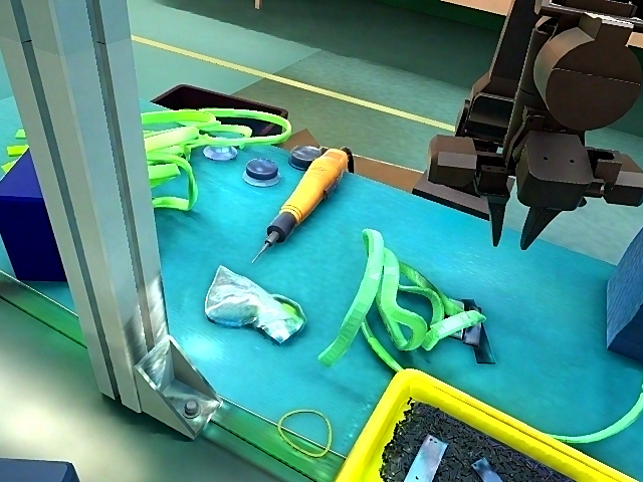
Depth reading at the yellow tray @ (560,454)? 40.5 centimeters
What depth would a depth sensor at the camera report for the flat green cable @ (376,248)? 43.0 centimeters
Work out whether the clear plastic bag @ (223,301) or the orange electric screwdriver @ (329,165) is the more distant one. the orange electric screwdriver
So how far is the clear plastic bag @ (223,301) from the flat green cable @ (376,248)? 18.1 centimeters
Identify whichever of point (522,181) and point (596,52) lies farther from the camera. point (522,181)
How far does the camera sit from point (368,403)? 45.4 centimeters
Work out how far point (578,142) is from the camera's viewpoint. 38.8 centimeters
